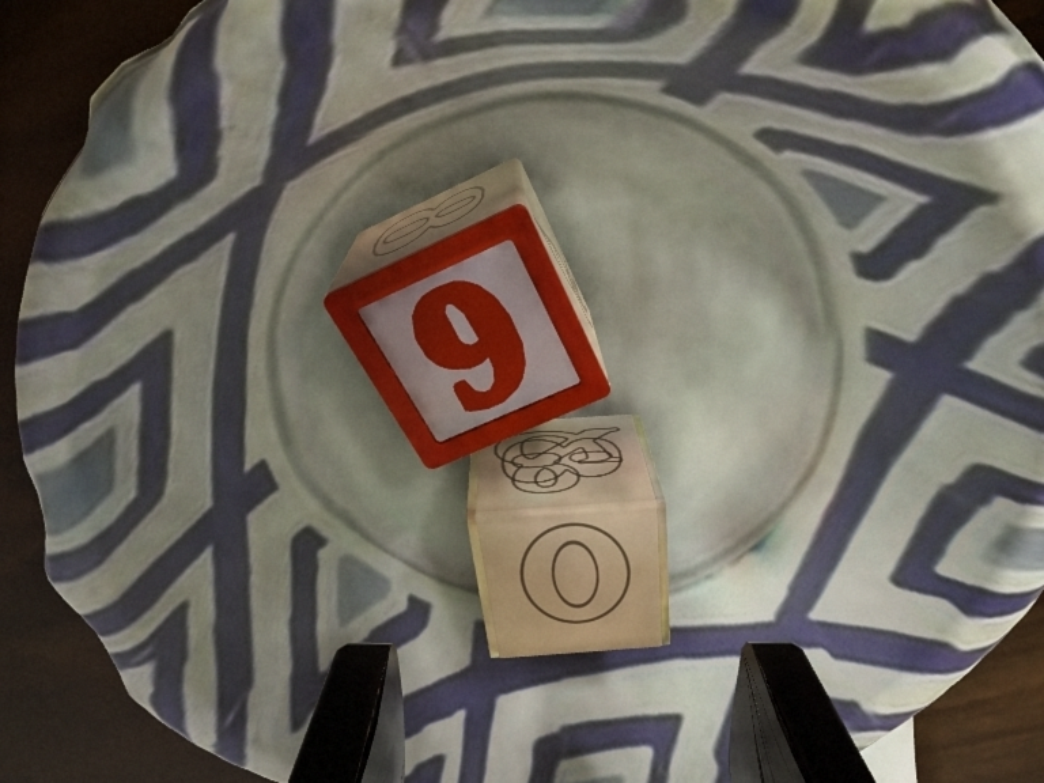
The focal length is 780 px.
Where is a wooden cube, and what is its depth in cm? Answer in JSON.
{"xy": [566, 496], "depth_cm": 12.0}
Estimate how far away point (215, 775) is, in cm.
19.1
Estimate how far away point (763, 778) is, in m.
0.083
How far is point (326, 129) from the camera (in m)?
0.100
